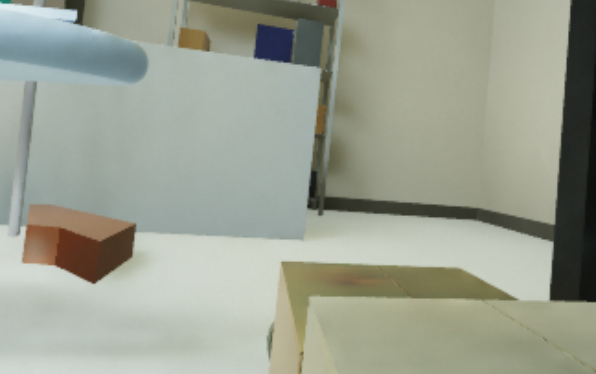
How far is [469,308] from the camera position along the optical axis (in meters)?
0.327

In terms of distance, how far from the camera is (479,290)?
1.834ft

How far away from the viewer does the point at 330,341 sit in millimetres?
258

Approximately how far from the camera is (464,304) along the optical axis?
33.6cm

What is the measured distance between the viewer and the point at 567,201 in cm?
45.5

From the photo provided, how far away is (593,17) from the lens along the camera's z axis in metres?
0.426

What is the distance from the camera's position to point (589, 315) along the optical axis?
319 millimetres

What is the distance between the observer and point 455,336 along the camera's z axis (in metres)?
0.271

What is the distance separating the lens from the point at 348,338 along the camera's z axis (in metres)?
0.264
